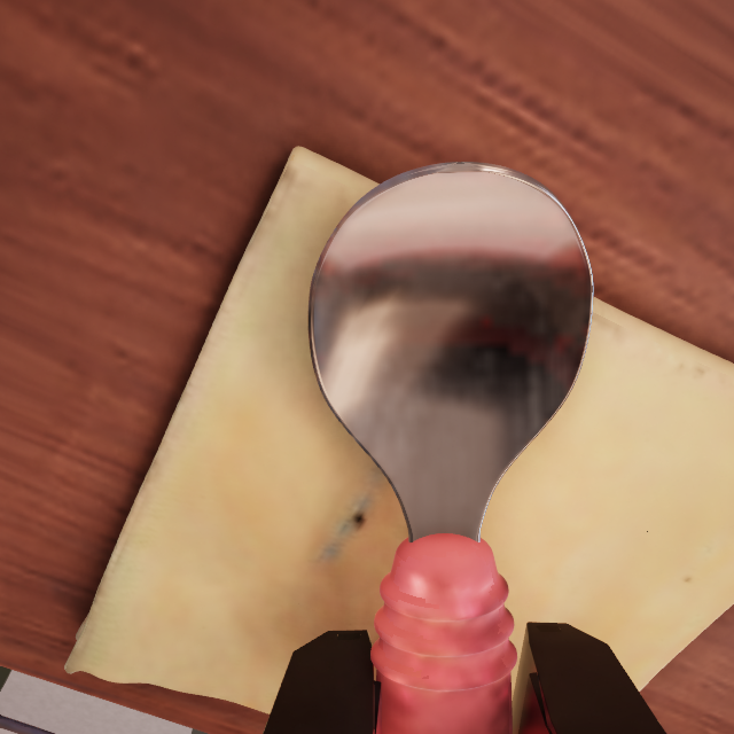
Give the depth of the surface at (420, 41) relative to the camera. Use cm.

9.3cm

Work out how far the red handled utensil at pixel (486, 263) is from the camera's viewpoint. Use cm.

7.7cm

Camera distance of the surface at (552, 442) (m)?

0.110m

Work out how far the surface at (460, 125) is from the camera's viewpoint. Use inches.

3.8in

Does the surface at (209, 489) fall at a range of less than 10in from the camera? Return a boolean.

True

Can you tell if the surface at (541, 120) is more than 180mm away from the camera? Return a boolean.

False

